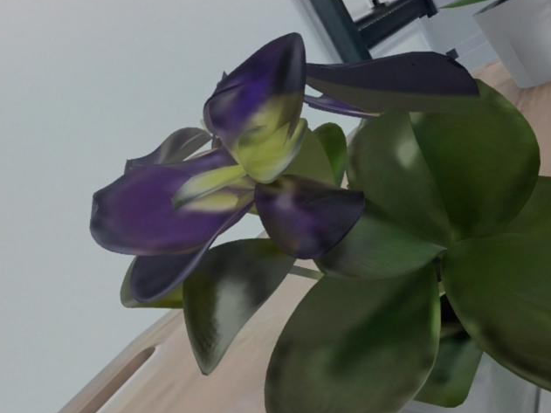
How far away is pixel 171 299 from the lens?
0.109 meters

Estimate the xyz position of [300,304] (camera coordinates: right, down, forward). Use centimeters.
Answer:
(0.4, 1.7, 8.1)

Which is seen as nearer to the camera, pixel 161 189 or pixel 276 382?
pixel 276 382

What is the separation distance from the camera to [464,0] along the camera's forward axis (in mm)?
479

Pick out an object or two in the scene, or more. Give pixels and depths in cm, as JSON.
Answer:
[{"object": "purple flowers", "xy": [472, 286], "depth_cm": 7.5}, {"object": "green leafy plant", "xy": [523, 41], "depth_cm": 46.2}]

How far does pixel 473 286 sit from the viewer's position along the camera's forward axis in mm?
75

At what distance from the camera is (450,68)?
77 mm

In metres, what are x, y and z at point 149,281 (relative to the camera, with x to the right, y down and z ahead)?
(-0.022, 0.013, 0.081)

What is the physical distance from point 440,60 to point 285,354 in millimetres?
56

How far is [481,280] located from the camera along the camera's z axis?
2.99 inches

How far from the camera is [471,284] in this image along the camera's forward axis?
76mm

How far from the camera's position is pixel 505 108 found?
0.096 m

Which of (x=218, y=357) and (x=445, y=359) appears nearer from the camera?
(x=218, y=357)

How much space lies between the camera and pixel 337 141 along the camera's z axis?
151mm

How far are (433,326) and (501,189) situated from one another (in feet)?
0.110

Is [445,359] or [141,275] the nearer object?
[141,275]

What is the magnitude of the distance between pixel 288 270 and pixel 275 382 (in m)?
0.019
